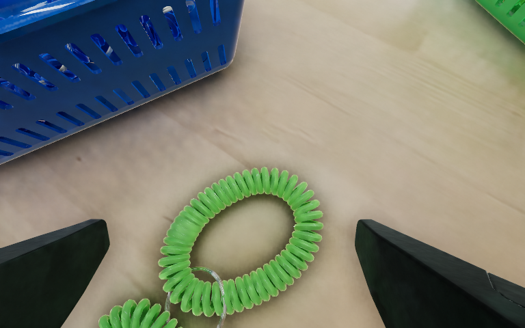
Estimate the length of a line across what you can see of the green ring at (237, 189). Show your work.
True size ≈ 5.9 cm
Opposite edges: (163, 286), (315, 199)
Size in pixels = √((315 - 163)² + (286 - 199)²) = 175 px
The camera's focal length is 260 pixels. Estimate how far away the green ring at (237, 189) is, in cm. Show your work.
Distance from the camera = focal length × true size / size in pixels = 260 × 5.9 / 175 = 8.8 cm
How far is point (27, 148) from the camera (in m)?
0.103
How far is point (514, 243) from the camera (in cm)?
9.7
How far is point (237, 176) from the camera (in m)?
0.096
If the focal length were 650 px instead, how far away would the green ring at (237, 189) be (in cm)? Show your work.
Distance from the camera = focal length × true size / size in pixels = 650 × 5.9 / 175 = 21.9 cm
